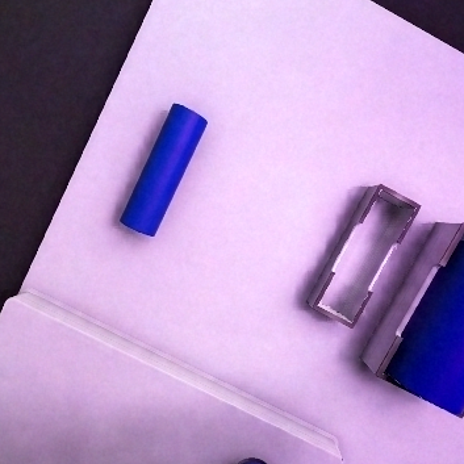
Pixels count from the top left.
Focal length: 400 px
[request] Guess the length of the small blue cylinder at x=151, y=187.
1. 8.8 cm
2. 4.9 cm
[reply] 2
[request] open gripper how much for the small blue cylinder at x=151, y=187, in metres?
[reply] 0.014 m
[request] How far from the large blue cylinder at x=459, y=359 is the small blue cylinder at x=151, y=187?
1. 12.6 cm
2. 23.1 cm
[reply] 1
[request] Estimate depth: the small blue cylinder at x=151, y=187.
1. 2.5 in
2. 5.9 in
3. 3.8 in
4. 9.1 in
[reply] 2
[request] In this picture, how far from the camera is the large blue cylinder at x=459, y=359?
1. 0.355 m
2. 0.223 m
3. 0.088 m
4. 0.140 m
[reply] 4
